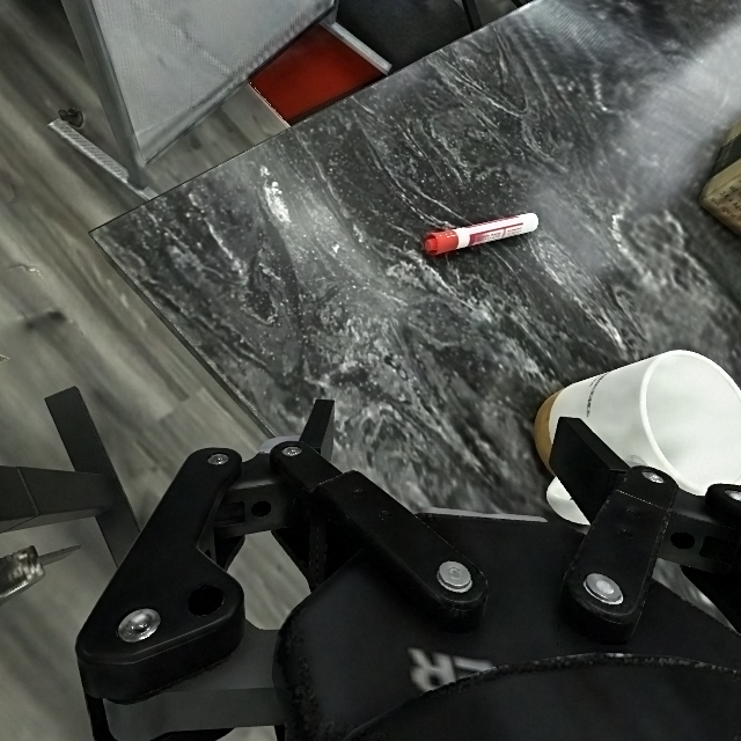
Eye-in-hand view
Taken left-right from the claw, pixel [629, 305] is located 0.226 m to the right.
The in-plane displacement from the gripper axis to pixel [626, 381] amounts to 0.131 m to the right and 0.018 m down.
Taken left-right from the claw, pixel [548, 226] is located 0.143 m to the right.
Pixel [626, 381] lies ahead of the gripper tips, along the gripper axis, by 0.092 m.
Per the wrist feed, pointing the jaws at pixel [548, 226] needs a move up.
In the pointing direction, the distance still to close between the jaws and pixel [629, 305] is 0.268 m.
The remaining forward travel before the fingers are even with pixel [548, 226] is 0.293 m.
